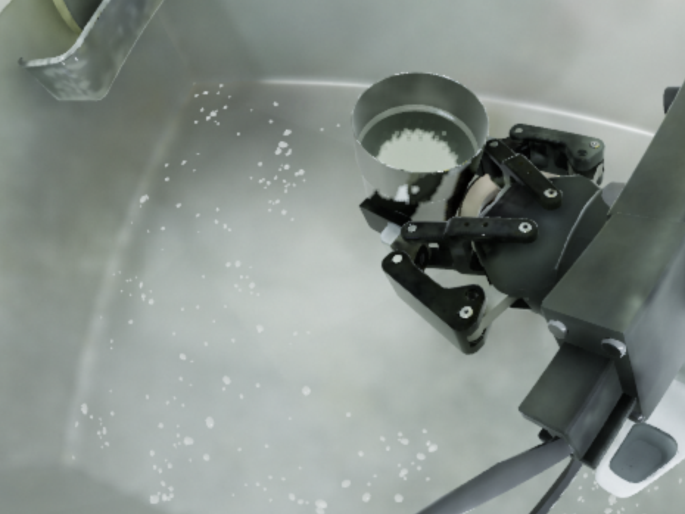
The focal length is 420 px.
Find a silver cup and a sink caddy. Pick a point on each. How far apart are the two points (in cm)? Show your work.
Silver cup: at (429, 137), depth ≈ 25.7 cm
Sink caddy: at (99, 56), depth ≈ 19.7 cm
Offset in the image plane ≈ 21.7 cm
Depth offset = 25.7 - 19.7 = 6.0 cm
Total distance = √(offset in the image plane² + depth offset²) = √(21.7² + 6.0²) = 22.5 cm
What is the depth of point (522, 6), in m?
0.260
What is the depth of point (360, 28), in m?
0.305
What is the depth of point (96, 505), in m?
0.203
